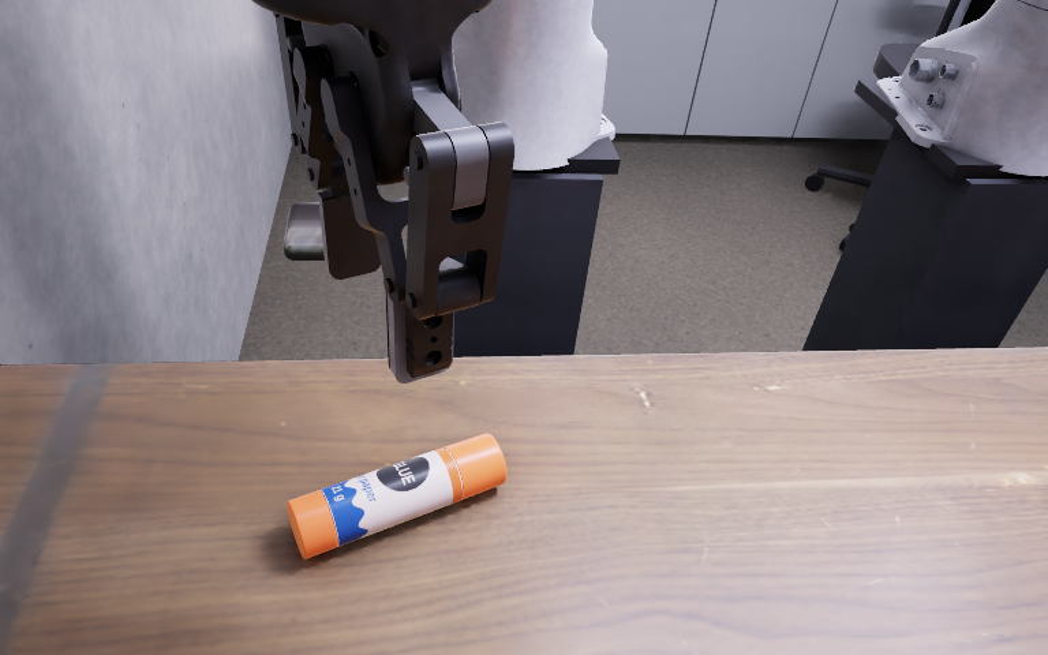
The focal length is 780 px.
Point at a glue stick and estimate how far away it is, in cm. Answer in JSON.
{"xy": [419, 489], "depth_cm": 37.3}
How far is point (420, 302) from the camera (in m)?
0.223
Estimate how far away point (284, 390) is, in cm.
44.9
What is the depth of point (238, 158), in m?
1.747
